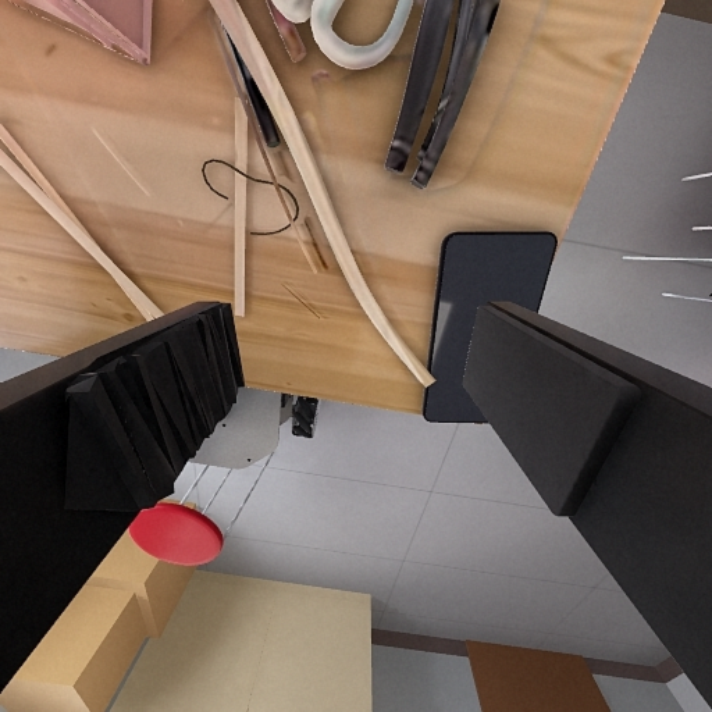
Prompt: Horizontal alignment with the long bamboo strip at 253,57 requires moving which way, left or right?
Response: Hmm, left.

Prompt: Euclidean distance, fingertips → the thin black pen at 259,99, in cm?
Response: Around 17.0 cm, I'd say.

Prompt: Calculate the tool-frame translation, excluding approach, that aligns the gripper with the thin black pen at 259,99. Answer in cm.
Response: It's 5.5 cm left and 10.2 cm up.

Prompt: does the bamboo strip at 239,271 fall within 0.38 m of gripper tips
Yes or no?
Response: yes

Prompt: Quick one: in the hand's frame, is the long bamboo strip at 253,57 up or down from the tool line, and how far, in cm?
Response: Move 11.8 cm up.

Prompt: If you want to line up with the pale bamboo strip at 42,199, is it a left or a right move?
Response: Left, as far as I can tell.

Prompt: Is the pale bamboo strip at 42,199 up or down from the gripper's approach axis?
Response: It's up.

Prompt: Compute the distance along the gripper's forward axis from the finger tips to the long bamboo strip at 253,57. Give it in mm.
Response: Around 123 mm to go.

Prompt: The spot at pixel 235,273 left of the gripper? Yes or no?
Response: yes

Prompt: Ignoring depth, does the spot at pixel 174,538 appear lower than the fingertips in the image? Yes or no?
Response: Yes.

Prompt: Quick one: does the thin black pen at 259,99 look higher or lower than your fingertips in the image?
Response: In the image, the thin black pen at 259,99 appears higher than the fingertips.

